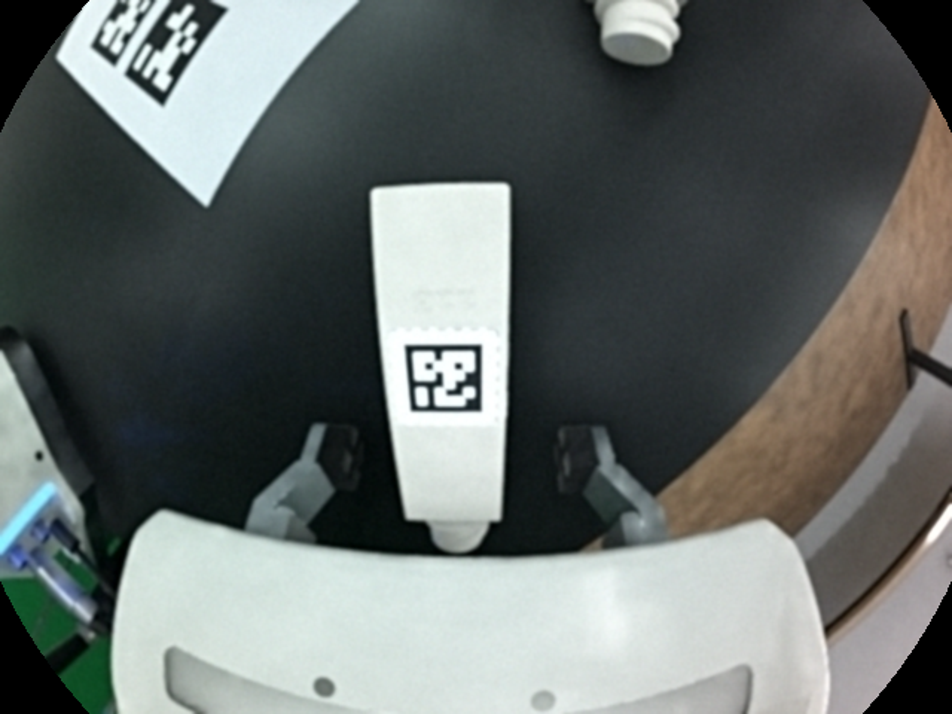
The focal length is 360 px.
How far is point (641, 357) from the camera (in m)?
0.124
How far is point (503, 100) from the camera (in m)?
0.092
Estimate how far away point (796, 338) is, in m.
0.121
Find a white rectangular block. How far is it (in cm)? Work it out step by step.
Position in the image: (449, 369)
Edge pixels: (383, 368), (507, 368)
Apparent size = 507 - 383 = 124 px
Actual size ~ 3.1 cm
Distance = focal length * actual size / apparent size = 360 * 3.1 / 124 = 9.0 cm
